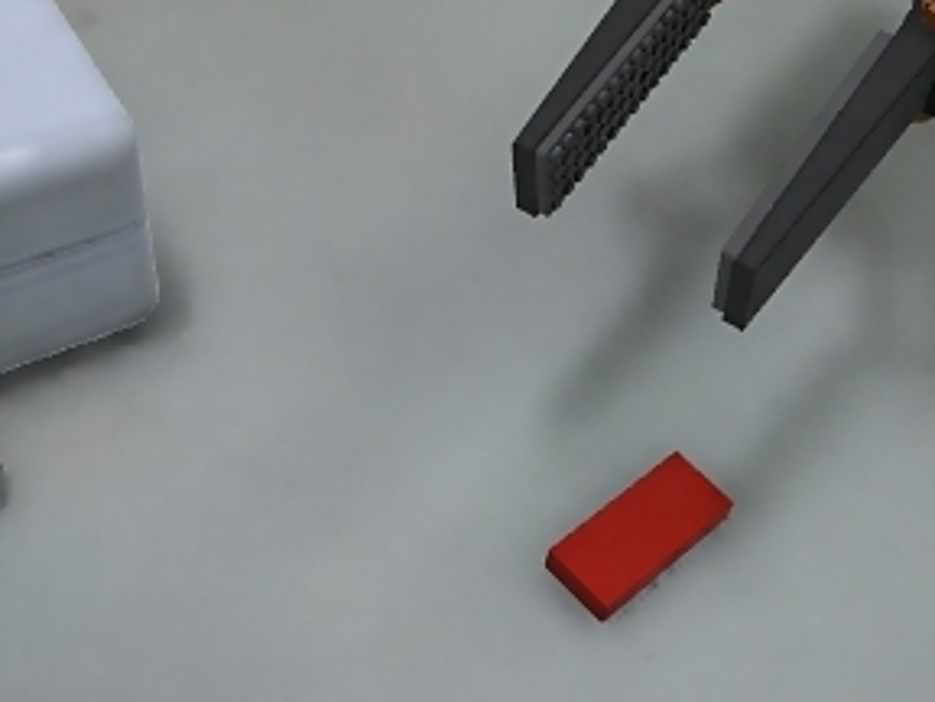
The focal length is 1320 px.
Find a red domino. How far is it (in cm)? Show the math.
Location: (598, 560)
Opposite edges: (611, 501), (668, 568)
Apparent size = √((668 − 611)² + (568 − 501)²) = 88 px
Physical size ≈ 2.0 cm
Distance from the camera = focal length × physical size / apparent size = 1320 × 2.0 / 88 = 30.0 cm
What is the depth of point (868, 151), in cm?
25.2
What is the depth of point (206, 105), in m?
0.360
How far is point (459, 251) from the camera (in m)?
0.345
